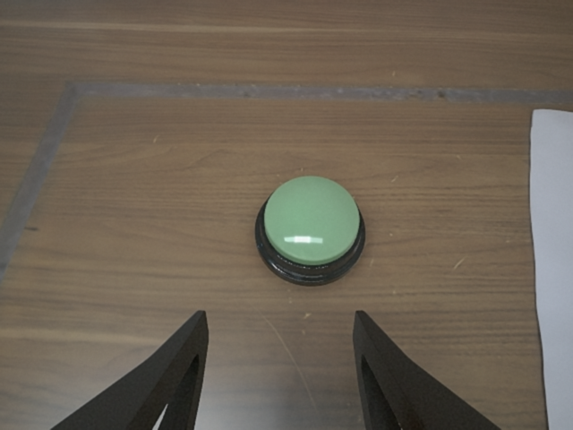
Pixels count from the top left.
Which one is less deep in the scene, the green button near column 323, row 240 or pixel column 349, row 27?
green button near column 323, row 240
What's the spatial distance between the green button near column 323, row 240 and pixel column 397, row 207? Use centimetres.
9
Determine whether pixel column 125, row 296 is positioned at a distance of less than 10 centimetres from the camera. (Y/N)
N
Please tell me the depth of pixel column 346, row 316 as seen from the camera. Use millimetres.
263
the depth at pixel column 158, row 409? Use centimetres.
9
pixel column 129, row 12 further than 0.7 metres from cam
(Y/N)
N
